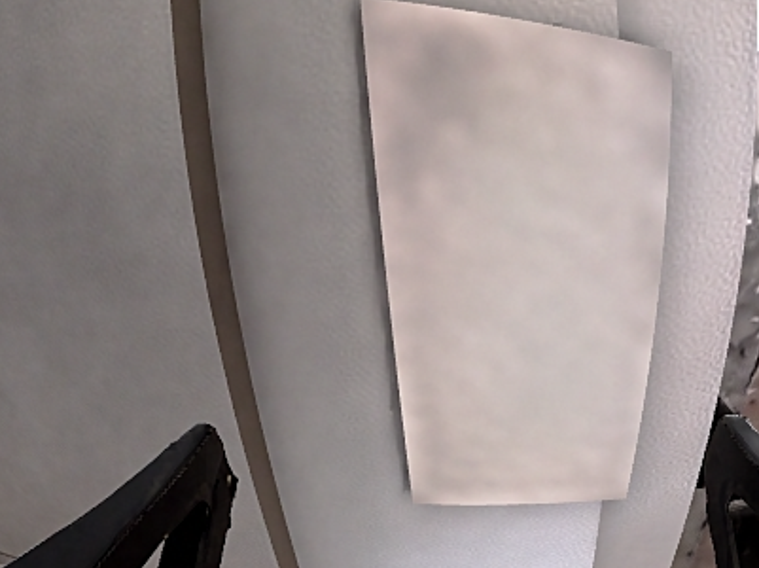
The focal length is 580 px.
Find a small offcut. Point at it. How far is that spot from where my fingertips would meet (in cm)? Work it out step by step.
Where the fingertips would meet: pixel (468, 456), depth: about 9.7 cm
Small offcut: pixel (561, 127), depth: about 13.5 cm
Forward = object depth - fingertip depth = 13.5 - 9.7 = 3.8 cm
Right of the fingertips: about 2.5 cm
Down from the fingertips: about -6.4 cm
Total distance = sqrt(forward^2 + right^2 + down^2) = sqrt(3.8^2 + 2.5^2 + (-6.4)^2) = 7.9 cm
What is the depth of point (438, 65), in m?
0.132
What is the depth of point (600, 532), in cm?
18.6
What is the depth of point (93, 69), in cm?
12.3
